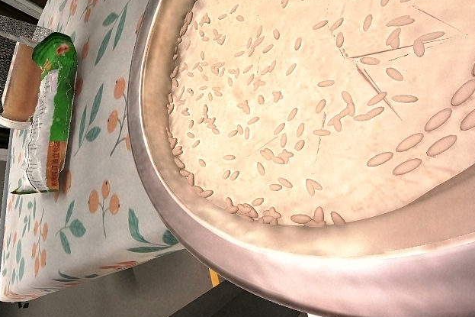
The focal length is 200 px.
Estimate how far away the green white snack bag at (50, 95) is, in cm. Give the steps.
Actual span ≈ 19.7 cm
Opposite edges: (35, 193), (60, 32)
Span in the image = sqrt((60 - 35)^2 + (193 - 32)^2) = 163 px
Distance = focal length * actual span / span in the image = 200 * 19.7 / 163 = 24.2 cm
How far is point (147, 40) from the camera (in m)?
0.085
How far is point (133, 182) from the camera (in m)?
0.150
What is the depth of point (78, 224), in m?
0.196
